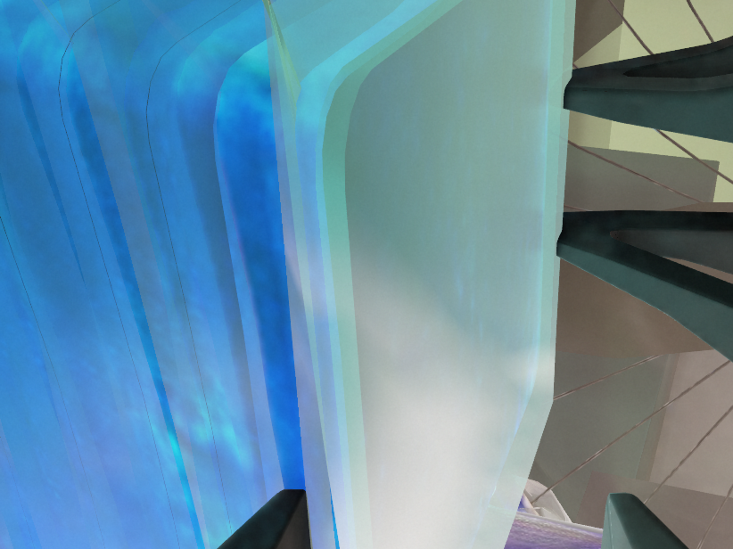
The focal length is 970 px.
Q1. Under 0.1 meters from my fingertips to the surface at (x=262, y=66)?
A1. yep

